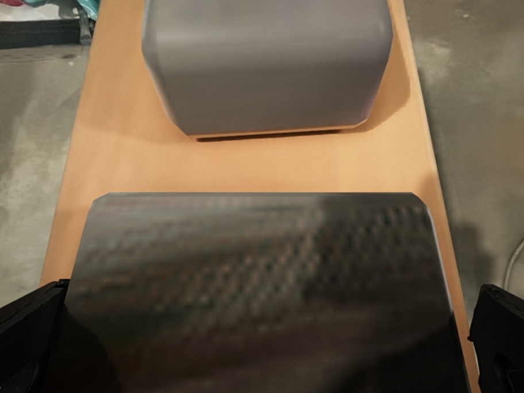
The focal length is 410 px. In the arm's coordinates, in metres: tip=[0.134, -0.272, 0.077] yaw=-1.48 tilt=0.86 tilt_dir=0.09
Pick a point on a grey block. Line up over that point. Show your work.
Grey block: at (278, 8)
Spot straight below the gripper: (273, 311)
Offset right in the picture ≈ 0.001 m
Offset up in the picture ≈ 0.073 m
Picture right, in the arm's axes = (cos(yaw), sin(yaw)) = (cos(-1.48), sin(-1.48)) = (0.091, -0.996)
Picture up, in the arm's axes = (-sin(yaw), cos(yaw)) = (0.996, 0.091)
Move = offset right × picture right + offset up × picture up = 0.001 × (0.091, -0.996) + 0.073 × (0.996, 0.091) = (0.073, 0.006) m
New position = tip + move = (0.134, -0.272) + (0.073, 0.006) = (0.207, -0.266) m
Distance to move = √(0.073² + 0.006²) = 0.073 m
Lined up before moving (within 0.02 m)? 0.073 ≥ 0.02, so no
